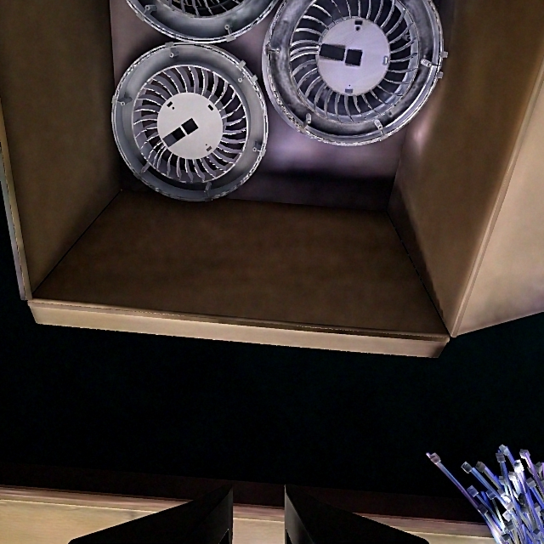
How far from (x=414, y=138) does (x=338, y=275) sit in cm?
18.7

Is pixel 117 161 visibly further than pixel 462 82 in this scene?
Yes

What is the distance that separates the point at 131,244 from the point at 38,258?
0.10m

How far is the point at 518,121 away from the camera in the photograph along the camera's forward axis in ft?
1.11

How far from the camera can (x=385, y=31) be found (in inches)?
21.61

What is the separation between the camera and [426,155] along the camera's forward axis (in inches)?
20.26

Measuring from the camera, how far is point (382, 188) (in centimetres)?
62.2

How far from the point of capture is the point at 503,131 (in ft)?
1.17

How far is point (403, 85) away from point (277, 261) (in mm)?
213

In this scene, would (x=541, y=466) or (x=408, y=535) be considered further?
(x=541, y=466)

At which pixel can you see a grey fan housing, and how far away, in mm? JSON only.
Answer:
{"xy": [422, 32], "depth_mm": 509}

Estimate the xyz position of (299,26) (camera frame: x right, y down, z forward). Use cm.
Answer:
(2.8, -24.8, 54.8)

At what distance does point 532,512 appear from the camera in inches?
11.97

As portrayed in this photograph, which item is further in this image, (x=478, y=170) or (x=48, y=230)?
(x=48, y=230)

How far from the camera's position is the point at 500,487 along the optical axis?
30.1 cm

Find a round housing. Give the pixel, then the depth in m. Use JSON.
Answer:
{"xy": [238, 24], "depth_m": 0.495}

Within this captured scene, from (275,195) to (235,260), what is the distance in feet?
0.54

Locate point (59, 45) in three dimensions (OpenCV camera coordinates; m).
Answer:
(-0.168, -0.178, 0.426)

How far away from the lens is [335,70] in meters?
0.50
